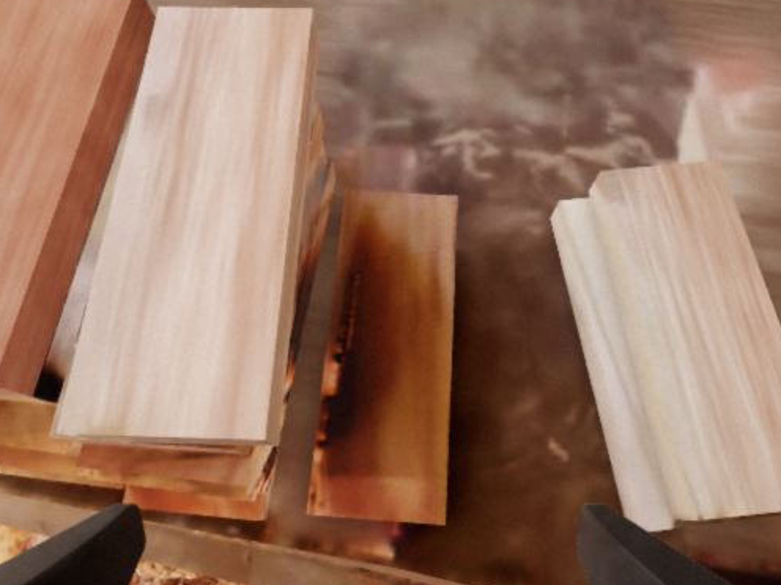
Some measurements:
How far should the end effector advance along its axis to be level with the orange-brown plank at 389,428? (in cm) Roughly is fine.
15 centimeters
How far should the end effector advance along its axis to be level with point 159,151? (in cm) Roughly is fine.
14 centimeters
How far should the end effector advance along its axis to be level with point 252,172? (in cm) Roughly is fine.
13 centimeters
How far should the end effector advance along its axis to be level with point 197,382? (in cm) Roughly is fine.
8 centimeters
For alignment with point 159,151, what lateral step should the arm take? (in cm) Roughly is fine.
Left 9 centimeters
Check: point 197,382 lies to the left of the end effector? True or false?
True
